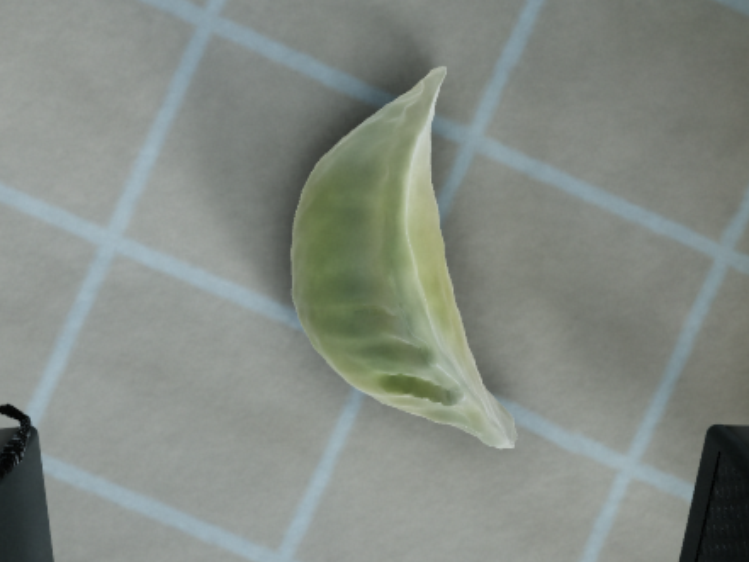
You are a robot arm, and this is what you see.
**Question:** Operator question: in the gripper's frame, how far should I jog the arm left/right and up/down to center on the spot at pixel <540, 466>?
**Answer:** right by 3 centimeters and down by 4 centimeters

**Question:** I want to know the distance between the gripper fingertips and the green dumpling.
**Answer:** 4 centimeters

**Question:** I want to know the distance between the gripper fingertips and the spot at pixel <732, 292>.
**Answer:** 9 centimeters

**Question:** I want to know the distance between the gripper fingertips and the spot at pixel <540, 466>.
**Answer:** 7 centimeters

